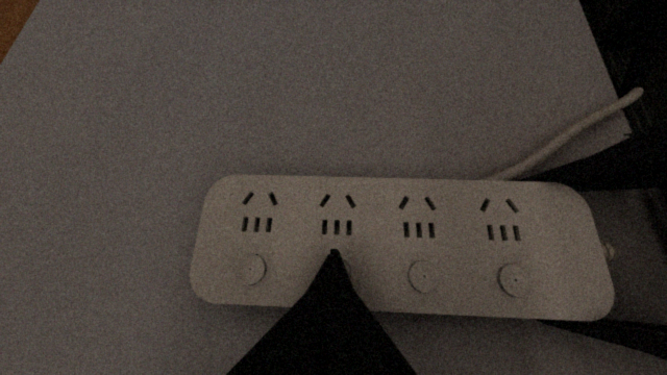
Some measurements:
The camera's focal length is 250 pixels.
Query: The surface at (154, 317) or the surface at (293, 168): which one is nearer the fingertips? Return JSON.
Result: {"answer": "surface at (293, 168)"}
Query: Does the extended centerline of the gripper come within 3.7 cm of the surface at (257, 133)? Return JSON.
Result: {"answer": false}
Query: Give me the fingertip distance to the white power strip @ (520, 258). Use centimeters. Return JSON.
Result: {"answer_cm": 9}
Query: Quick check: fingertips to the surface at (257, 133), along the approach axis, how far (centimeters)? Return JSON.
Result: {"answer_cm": 10}
